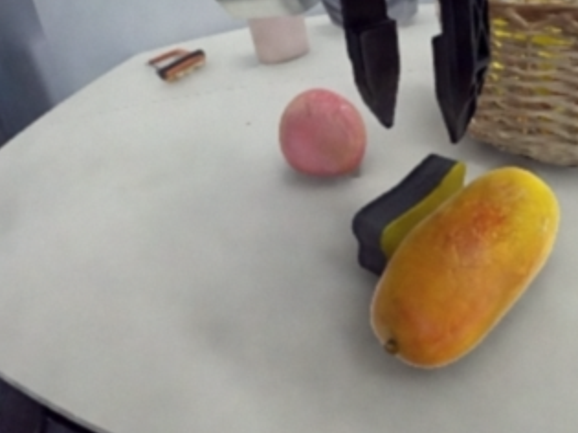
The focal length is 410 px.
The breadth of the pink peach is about 6 centimeters.
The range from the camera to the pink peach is 25 centimeters.
